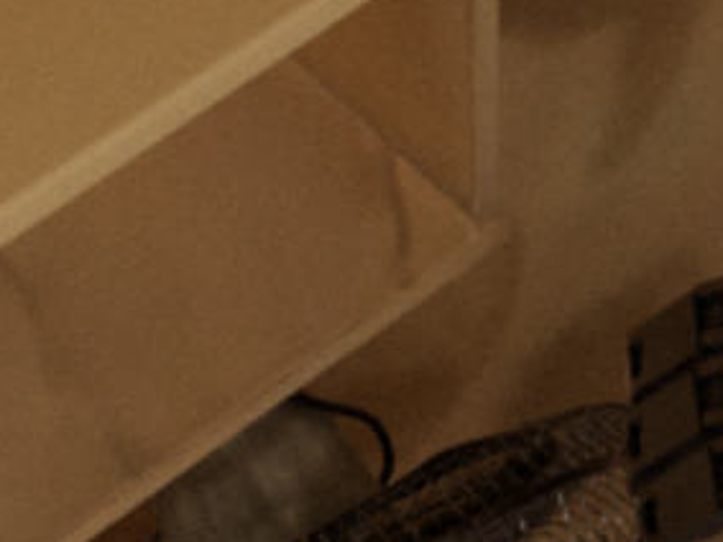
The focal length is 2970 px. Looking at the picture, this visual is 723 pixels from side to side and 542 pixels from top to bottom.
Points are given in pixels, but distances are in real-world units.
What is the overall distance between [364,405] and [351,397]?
0.084 feet

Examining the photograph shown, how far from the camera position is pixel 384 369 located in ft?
7.215

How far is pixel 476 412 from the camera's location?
92.89 inches

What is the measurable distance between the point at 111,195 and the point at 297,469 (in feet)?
0.655

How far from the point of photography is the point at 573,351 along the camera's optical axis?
2408mm

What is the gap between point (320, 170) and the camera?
5.401ft

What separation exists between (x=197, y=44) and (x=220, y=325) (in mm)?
284

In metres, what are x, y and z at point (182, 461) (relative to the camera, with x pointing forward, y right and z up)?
(1.560, -0.093, -0.100)

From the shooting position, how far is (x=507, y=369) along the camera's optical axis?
2.345m

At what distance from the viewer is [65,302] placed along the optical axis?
1605 millimetres

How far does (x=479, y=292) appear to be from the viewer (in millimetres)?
2221

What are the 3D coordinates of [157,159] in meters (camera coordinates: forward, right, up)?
(1.655, -0.114, 0.062)

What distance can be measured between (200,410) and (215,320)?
56 millimetres

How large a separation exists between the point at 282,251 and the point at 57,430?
15.9 cm

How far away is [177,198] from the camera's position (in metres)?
1.640

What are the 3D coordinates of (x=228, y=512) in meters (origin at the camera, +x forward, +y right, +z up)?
(1.717, -0.076, -0.139)

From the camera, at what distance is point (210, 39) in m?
1.343

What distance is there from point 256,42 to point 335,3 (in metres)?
0.045
